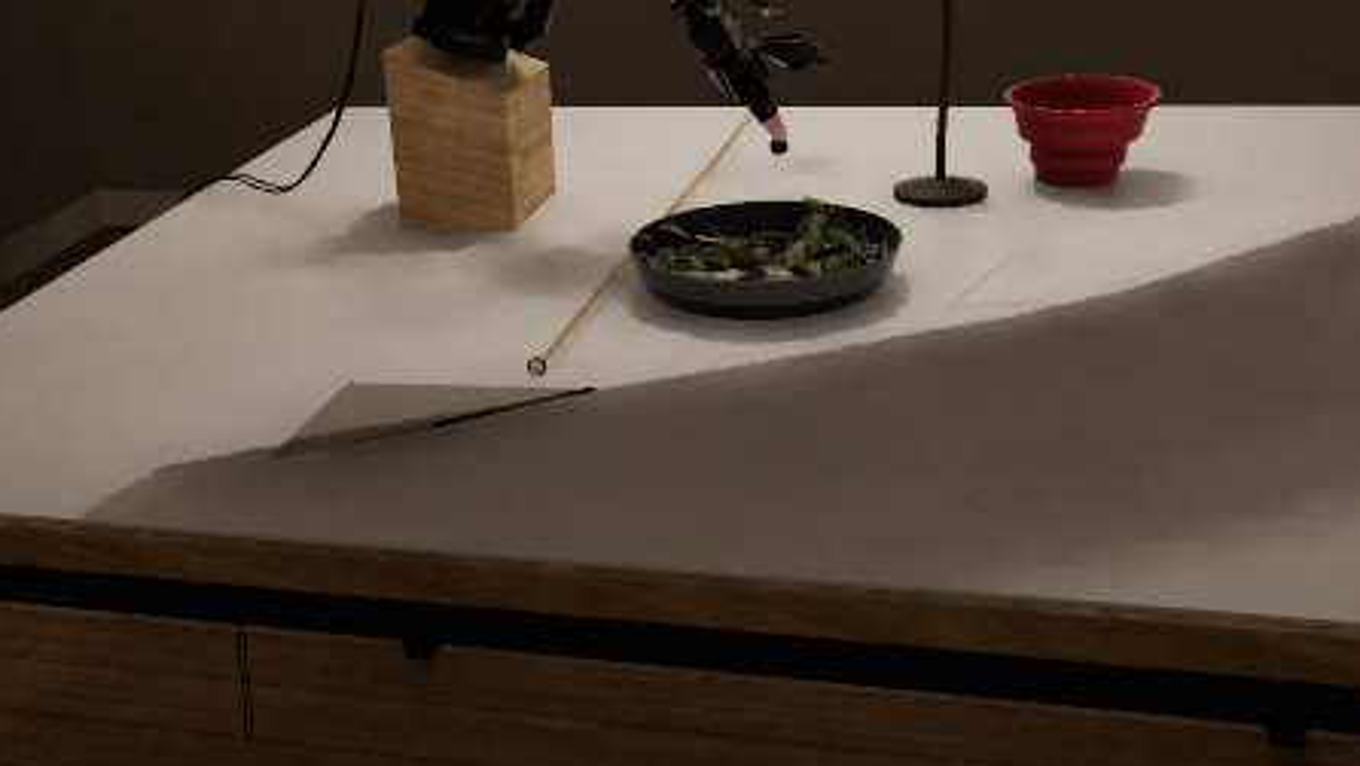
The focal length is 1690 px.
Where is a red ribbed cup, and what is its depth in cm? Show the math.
Location: (1050, 120)
Opposite edges: (1018, 132), (1143, 132)
Span in the image = 1143 - 1018 = 125 px
Real span ~ 10.7 cm
Depth = focal length * real span / span in the image = 1690 * 10.7 / 125 = 144.7 cm
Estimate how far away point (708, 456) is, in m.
1.070
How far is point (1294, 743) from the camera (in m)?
1.992
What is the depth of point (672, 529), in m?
0.982
